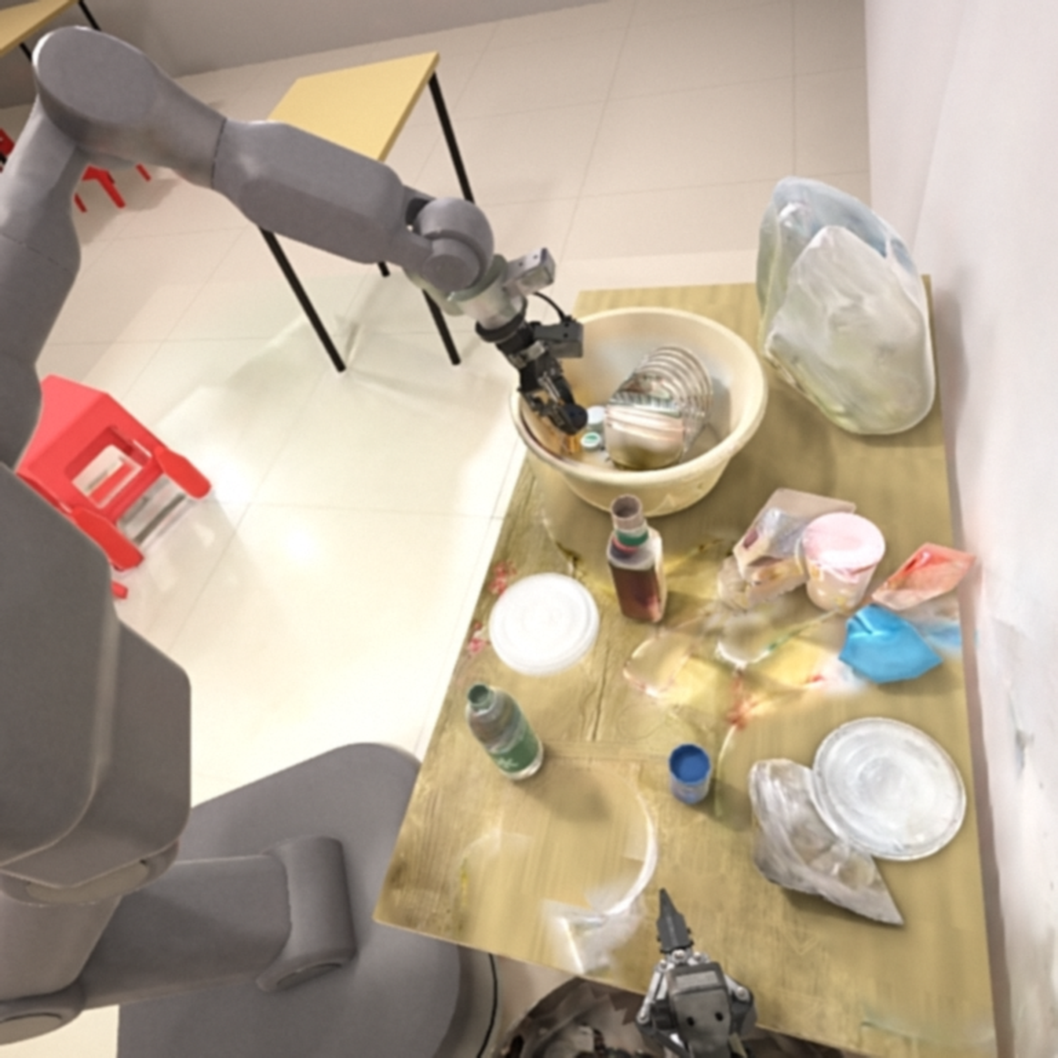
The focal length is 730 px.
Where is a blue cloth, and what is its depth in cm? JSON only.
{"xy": [872, 639], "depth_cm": 81.4}
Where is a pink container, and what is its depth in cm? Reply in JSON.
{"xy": [845, 577], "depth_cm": 81.9}
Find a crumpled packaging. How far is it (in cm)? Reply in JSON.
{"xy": [772, 536], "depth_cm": 89.8}
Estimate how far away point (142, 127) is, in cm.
66.7
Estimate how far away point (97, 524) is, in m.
2.040
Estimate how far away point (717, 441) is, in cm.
108.4
